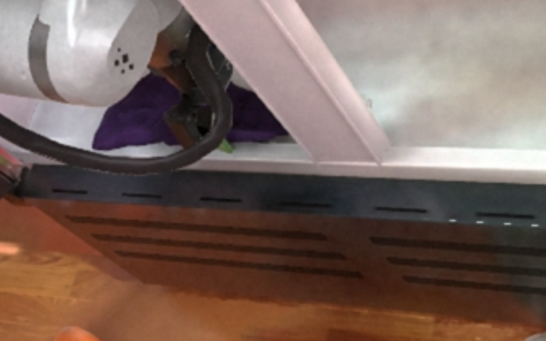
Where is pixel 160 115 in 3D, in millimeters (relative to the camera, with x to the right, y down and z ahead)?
(-131, -64, 1186)

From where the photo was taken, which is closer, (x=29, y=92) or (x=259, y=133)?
(x=29, y=92)

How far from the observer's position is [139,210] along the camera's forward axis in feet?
4.00

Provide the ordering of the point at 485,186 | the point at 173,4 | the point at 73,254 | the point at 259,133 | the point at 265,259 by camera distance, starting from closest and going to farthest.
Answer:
the point at 173,4 < the point at 485,186 < the point at 259,133 < the point at 265,259 < the point at 73,254

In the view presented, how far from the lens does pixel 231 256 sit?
1.29 meters

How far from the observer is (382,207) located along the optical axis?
1.05 m

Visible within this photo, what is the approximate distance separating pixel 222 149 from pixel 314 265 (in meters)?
0.21

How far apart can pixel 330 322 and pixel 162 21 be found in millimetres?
600

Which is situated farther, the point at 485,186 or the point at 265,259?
the point at 265,259

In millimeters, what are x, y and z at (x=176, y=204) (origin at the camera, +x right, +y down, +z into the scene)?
(-111, 39, 1171)

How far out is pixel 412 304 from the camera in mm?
1289

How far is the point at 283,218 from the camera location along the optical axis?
112.1 centimetres

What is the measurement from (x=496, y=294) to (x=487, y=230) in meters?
0.19

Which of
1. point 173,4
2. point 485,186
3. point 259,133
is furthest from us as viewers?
point 259,133

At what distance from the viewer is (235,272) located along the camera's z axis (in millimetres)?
1352

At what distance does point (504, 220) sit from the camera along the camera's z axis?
989mm

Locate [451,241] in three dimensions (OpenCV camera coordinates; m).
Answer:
(0.187, 0.074, 1.059)

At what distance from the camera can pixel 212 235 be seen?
123.3cm

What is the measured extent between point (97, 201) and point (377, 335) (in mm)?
417

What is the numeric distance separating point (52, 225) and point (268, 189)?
2.232 ft

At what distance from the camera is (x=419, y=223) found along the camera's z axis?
1036 mm

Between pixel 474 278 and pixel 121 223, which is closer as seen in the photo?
pixel 474 278

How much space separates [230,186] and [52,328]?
0.58 metres
